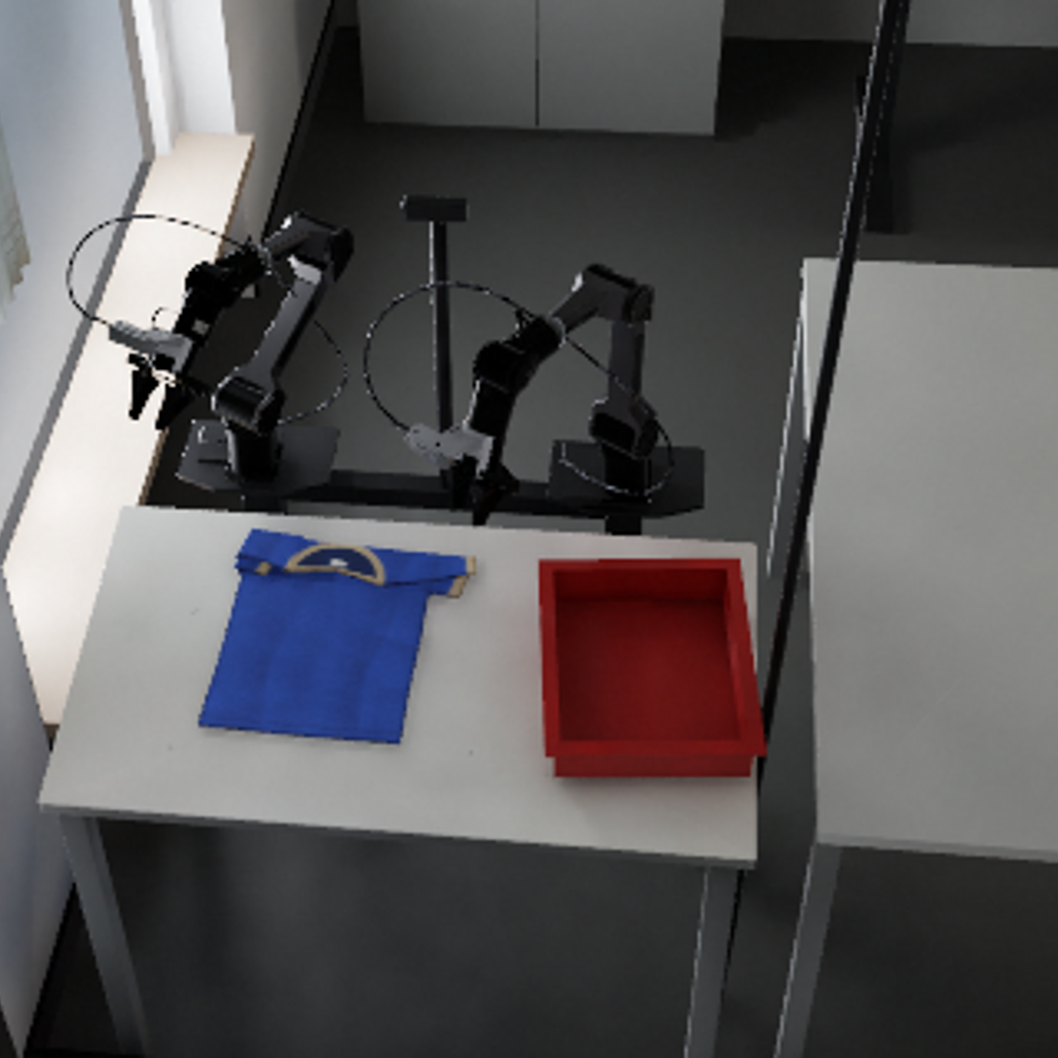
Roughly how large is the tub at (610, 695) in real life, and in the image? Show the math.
Actual size ≈ 29.2 cm
Edges: (543, 667), (753, 667)
Apparent size = 753 − 543 = 210 px
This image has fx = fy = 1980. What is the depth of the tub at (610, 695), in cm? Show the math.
Distance from the camera = focal length × actual size / apparent size = 1980 × 29.2 / 210 = 275.3 cm
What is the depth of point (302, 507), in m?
4.20
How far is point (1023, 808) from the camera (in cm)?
263.4
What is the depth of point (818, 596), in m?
2.92
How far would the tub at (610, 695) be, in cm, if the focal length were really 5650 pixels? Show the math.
Distance from the camera = focal length × actual size / apparent size = 5650 × 29.2 / 210 = 785.6 cm
